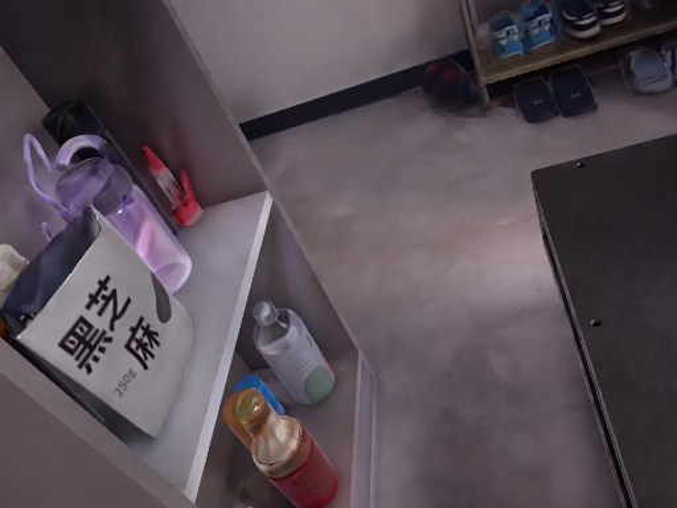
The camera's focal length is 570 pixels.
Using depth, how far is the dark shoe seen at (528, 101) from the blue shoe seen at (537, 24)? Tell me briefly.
The distance is about 19 cm.

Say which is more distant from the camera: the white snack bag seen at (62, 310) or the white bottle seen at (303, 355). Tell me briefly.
The white bottle is further.

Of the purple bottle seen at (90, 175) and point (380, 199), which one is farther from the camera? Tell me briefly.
Point (380, 199) is deeper.

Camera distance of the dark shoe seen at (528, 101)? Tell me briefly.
Somewhere near 152 cm.

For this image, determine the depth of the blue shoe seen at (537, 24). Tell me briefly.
Maybe 149 cm.

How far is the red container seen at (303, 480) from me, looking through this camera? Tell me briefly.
79 cm, roughly.

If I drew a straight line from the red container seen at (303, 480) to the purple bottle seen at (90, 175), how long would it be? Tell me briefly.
That's roughly 49 cm.

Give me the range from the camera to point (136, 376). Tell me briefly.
It's roughly 53 cm from the lens.

